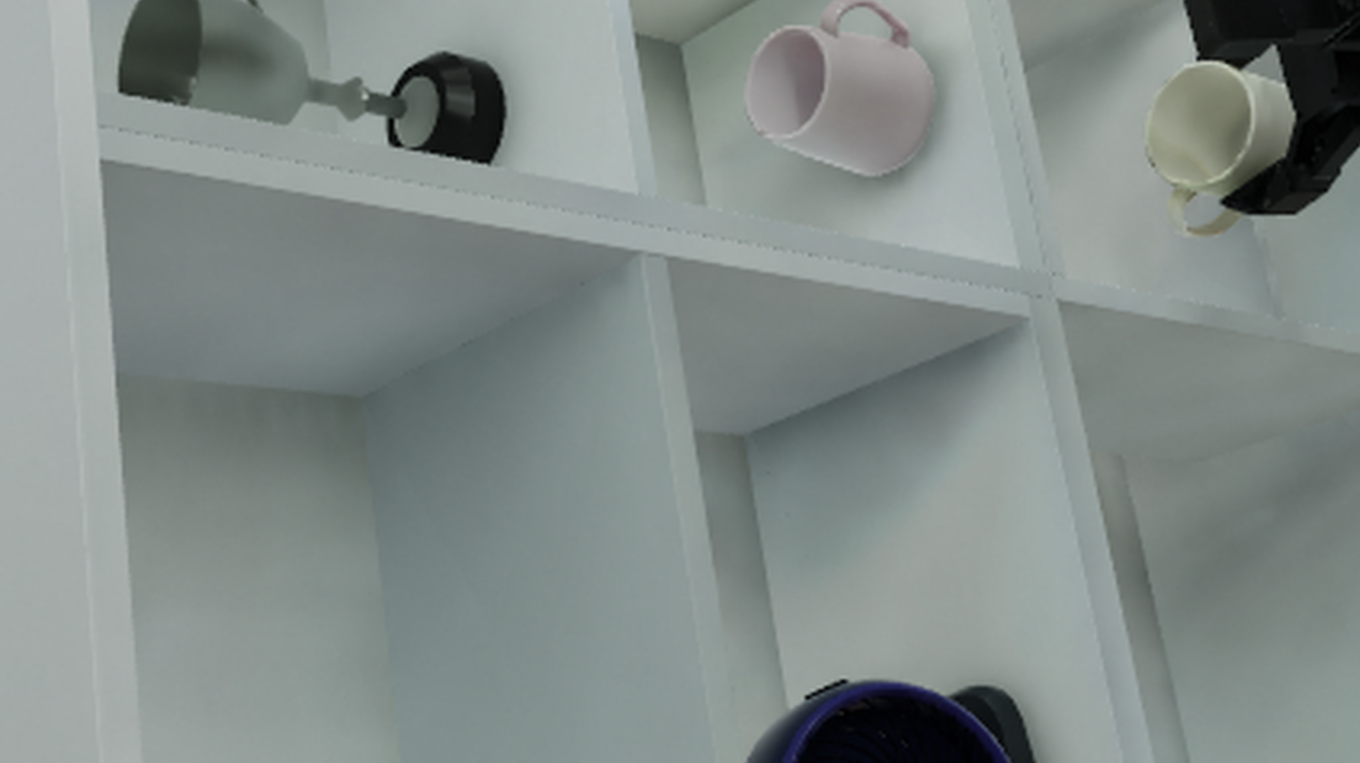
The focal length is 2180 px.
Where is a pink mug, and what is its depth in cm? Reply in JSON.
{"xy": [880, 91], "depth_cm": 132.1}
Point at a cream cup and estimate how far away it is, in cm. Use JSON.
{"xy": [1198, 129], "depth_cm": 144.7}
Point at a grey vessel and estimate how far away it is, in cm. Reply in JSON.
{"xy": [165, 33], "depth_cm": 112.4}
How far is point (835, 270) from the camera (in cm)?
118.0
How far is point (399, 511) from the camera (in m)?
1.216
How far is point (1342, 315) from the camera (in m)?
1.728
